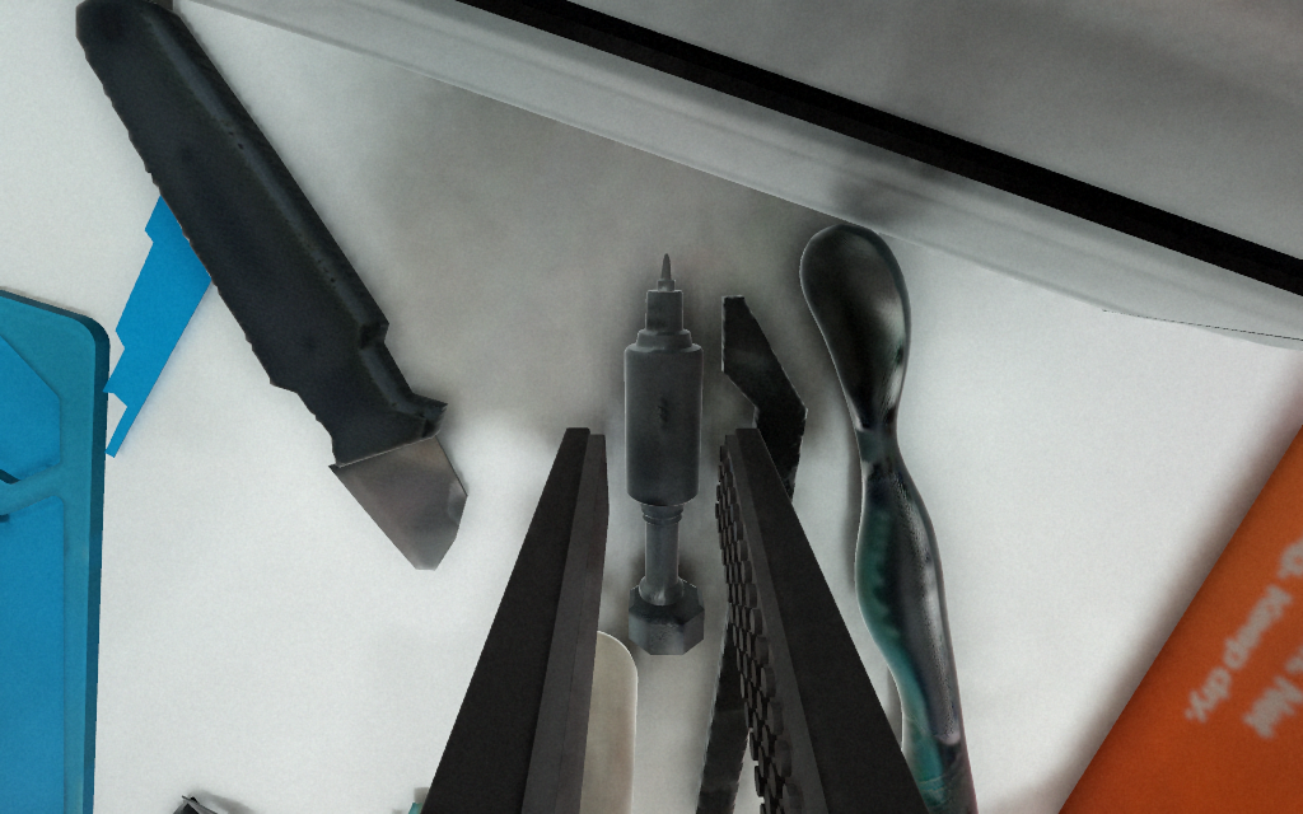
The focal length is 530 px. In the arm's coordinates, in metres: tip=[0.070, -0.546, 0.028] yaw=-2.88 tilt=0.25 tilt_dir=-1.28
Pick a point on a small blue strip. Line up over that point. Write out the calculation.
Small blue strip: at (168, 290)
Where the gripper would land: (661, 452)
Offset right in the image ≈ -0.100 m
Offset up in the image ≈ 0.035 m
Image right, in the arm's axes = (cos(yaw), sin(yaw)) = (cos(-2.88), sin(-2.88)) = (-0.966, -0.259)
Image up, in the arm's axes = (-sin(yaw), cos(yaw)) = (0.259, -0.966)
Move = offset right × image right + offset up × image up = -0.100 × (-0.966, -0.259) + 0.035 × (0.259, -0.966) = (0.106, -0.008) m
New position = tip + move = (0.070, -0.546) + (0.106, -0.008) = (0.176, -0.554) m
Distance to move = √(0.106² + (-0.008)²) = 0.106 m
Lined up already (within 0.02 m)? 0.106 ≥ 0.02, so no
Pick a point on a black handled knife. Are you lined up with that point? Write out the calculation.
Black handled knife: at (274, 298)
Where the gripper would land: (661, 452)
Offset right in the image ≈ -0.076 m
Offset up in the image ≈ 0.034 m
Image right, in the arm's axes = (cos(yaw), sin(yaw)) = (cos(-2.88), sin(-2.88)) = (-0.966, -0.259)
Image up, in the arm's axes = (-sin(yaw), cos(yaw)) = (0.259, -0.966)
Move = offset right × image right + offset up × image up = -0.076 × (-0.966, -0.259) + 0.034 × (0.259, -0.966) = (0.082, -0.013) m
New position = tip + move = (0.070, -0.546) + (0.082, -0.013) = (0.152, -0.559) m
Distance to move = √(0.082² + (-0.013)²) = 0.083 m
Lined up (within 0.02 m)? 0.083 ≥ 0.02, so no
